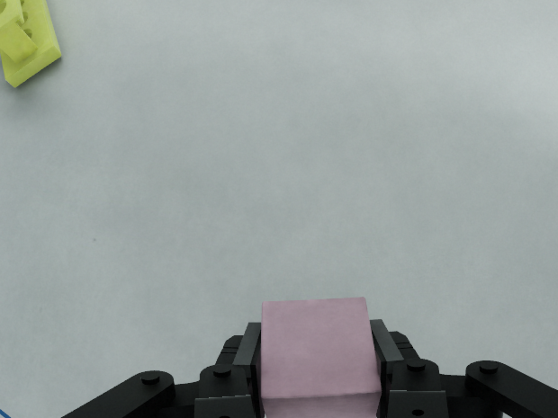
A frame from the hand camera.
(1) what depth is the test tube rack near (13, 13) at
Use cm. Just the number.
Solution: 24.1
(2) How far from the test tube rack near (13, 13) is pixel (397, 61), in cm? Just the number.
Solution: 25.8
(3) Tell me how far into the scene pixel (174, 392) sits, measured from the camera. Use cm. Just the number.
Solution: 10.5
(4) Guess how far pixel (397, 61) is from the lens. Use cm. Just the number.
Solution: 26.2
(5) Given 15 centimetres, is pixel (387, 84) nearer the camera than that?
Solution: no
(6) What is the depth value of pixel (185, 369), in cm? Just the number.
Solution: 22.8
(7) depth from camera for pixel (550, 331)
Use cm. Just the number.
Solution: 21.4
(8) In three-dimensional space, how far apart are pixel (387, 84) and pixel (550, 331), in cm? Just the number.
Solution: 17.9
